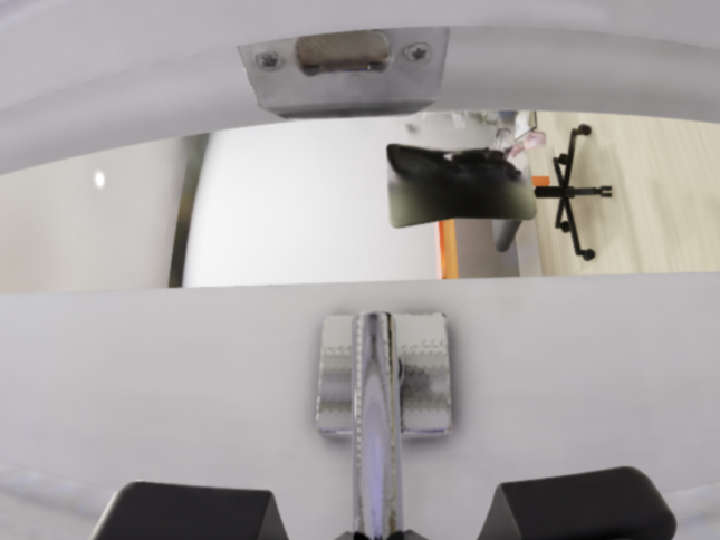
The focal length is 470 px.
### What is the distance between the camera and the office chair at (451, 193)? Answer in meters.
1.941

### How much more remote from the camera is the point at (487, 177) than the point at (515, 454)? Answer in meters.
1.743

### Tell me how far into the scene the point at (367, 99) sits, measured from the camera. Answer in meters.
0.140

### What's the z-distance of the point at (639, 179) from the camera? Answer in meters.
1.580

